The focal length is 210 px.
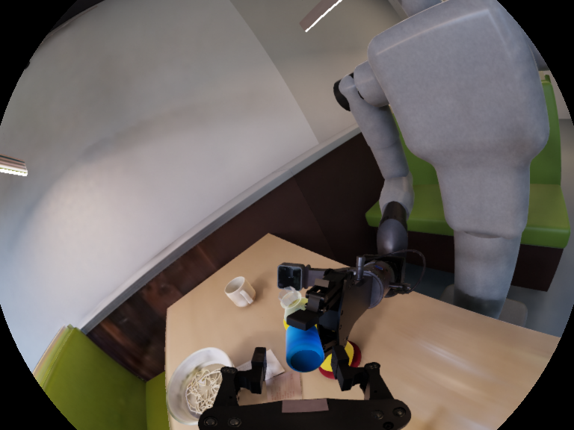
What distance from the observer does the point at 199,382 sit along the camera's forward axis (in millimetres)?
343

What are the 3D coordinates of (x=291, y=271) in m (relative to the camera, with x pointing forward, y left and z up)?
(0.329, -0.007, -0.092)

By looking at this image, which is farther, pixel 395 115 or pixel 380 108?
pixel 380 108

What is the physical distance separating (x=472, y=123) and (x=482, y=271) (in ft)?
0.948

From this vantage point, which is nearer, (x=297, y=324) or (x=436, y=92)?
(x=297, y=324)

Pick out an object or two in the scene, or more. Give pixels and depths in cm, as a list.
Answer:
- mug [244,296]: 60.3 cm

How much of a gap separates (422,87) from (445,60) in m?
0.055

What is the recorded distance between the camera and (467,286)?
0.318 metres

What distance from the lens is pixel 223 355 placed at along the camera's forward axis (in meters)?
0.367

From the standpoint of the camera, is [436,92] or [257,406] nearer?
[257,406]

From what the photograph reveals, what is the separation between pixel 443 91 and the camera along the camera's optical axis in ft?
0.586

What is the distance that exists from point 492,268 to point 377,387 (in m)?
0.389

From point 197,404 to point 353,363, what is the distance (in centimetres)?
34.7

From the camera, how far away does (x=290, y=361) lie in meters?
0.112

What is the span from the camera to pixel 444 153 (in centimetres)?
23.6

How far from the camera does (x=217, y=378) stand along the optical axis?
0.345 meters

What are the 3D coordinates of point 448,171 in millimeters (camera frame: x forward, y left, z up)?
(256, -259, 70)

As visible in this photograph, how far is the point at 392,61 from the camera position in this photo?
207 mm
